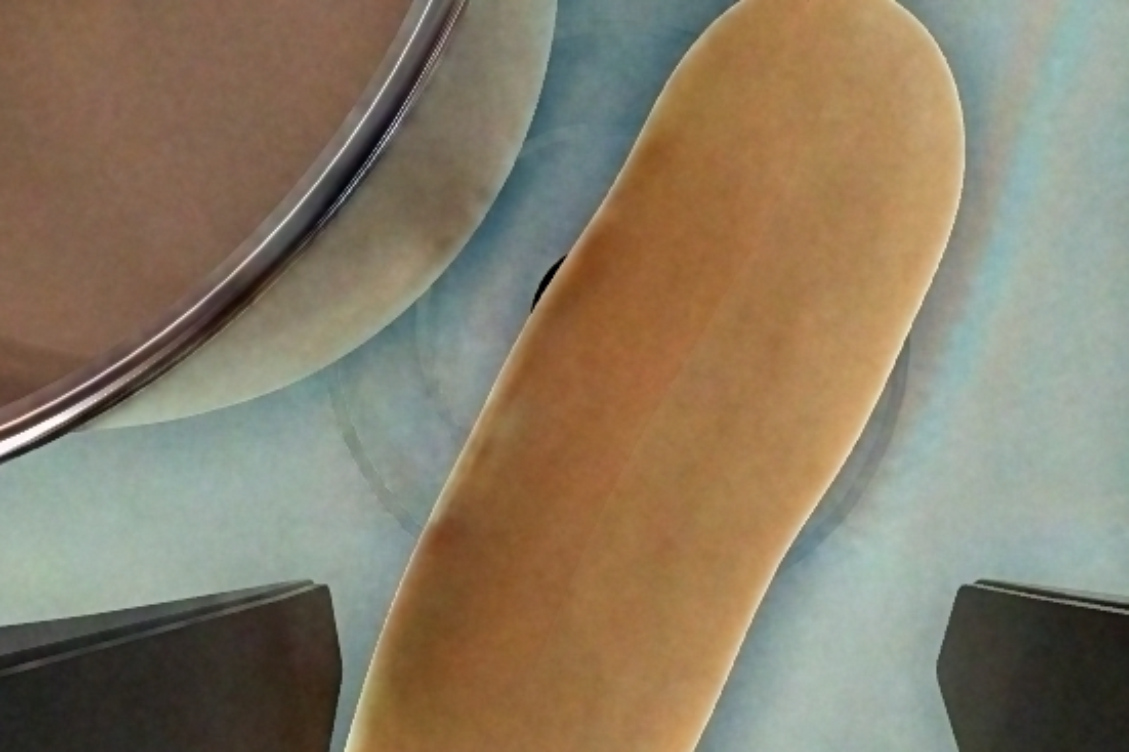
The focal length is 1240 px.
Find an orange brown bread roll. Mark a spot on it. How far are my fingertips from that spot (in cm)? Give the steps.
Where the fingertips would meet: pixel (641, 622), depth ~ 10.9 cm
Orange brown bread roll: pixel (593, 681), depth ~ 10.7 cm
Ahead = object depth - fingertip depth = 10.7 - 10.9 = -0.2 cm
Right of the fingertips ~ -0.4 cm
Down from the fingertips ~ 0.5 cm
Straight-line distance = sqrt(ahead**2 + right**2 + down**2) = sqrt((-0.2)**2 + (-0.4)**2 + 0.5**2) = 0.7 cm
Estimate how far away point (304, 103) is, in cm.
12.8
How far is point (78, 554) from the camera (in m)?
0.135
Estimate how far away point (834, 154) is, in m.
0.105
